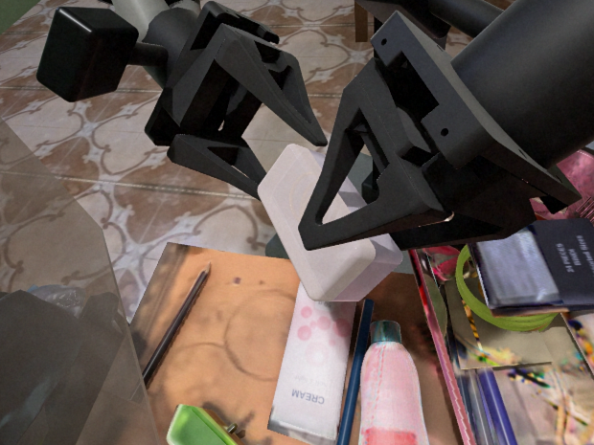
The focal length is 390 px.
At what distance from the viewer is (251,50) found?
0.222 metres

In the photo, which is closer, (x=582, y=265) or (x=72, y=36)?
(x=72, y=36)

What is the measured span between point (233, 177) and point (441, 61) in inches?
6.00

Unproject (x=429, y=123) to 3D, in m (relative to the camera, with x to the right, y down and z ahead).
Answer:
(0.041, -0.030, 0.120)

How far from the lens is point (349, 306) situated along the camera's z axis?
0.962 ft

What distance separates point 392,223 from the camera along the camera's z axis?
0.145m

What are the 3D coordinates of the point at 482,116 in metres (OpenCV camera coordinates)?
(0.057, -0.033, 0.119)

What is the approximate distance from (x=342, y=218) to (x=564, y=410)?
0.197 meters

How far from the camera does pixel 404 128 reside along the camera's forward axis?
14.0 centimetres

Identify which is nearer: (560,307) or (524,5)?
(524,5)

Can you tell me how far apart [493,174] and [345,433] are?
19.6 cm

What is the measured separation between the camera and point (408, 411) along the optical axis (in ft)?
0.819

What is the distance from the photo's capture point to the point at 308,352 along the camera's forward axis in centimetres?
27.9

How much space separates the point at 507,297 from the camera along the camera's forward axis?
257mm

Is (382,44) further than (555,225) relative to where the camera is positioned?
No

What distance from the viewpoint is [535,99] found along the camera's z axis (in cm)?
12.5

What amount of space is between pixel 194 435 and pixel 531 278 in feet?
0.763
